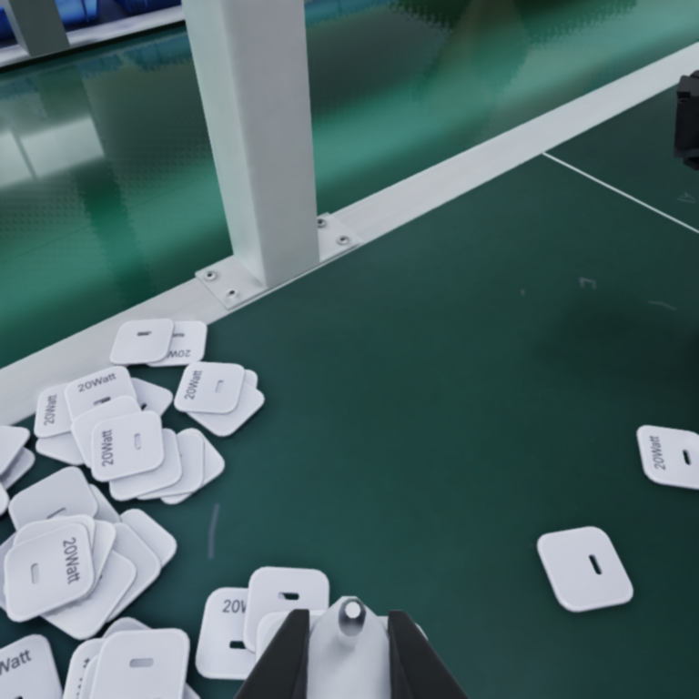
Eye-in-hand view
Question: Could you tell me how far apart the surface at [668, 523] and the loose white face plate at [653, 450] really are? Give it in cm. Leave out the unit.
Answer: 3.6

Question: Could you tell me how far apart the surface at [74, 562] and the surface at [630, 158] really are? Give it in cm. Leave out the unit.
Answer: 45.5

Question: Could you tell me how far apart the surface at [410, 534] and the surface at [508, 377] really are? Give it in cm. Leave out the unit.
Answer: 10.3

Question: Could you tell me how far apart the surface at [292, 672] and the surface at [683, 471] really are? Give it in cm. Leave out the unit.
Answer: 24.3

